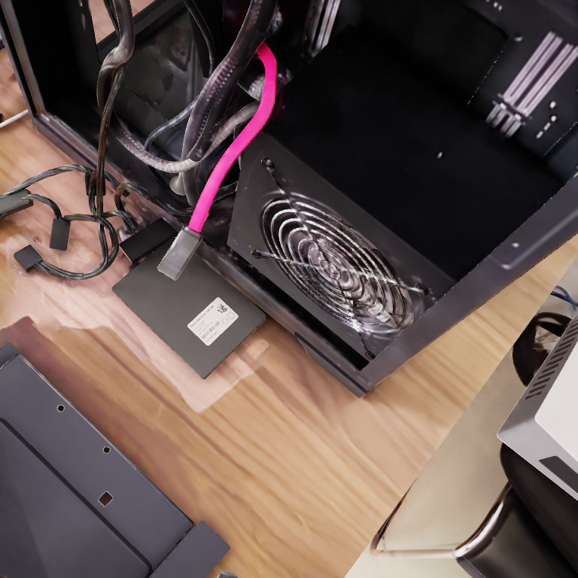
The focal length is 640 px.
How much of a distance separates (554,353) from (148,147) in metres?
0.730

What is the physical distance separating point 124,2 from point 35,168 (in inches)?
10.06

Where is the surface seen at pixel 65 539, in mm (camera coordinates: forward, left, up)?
(419, 147, -164)

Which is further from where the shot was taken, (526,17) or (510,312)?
(510,312)

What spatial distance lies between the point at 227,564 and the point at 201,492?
51 mm

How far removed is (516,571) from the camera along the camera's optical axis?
0.894 m

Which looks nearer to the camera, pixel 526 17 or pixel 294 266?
pixel 526 17

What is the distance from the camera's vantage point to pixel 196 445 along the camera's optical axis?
0.462 metres

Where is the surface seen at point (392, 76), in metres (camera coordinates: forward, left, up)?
(0.333, -0.054, 0.111)

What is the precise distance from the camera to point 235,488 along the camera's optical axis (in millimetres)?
456

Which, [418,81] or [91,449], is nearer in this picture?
[418,81]

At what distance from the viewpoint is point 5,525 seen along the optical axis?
41.3 cm

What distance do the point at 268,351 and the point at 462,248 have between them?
22.4 cm

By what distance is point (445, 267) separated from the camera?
30.3 cm

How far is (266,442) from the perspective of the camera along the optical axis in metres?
0.471

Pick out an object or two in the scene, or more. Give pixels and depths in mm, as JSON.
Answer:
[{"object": "black cables", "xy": [116, 85], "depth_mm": 360}, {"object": "black power cable", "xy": [153, 237], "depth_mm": 488}, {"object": "pink data cable", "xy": [181, 247], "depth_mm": 320}]

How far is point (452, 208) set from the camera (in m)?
0.313

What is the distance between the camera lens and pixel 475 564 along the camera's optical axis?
90.8 cm
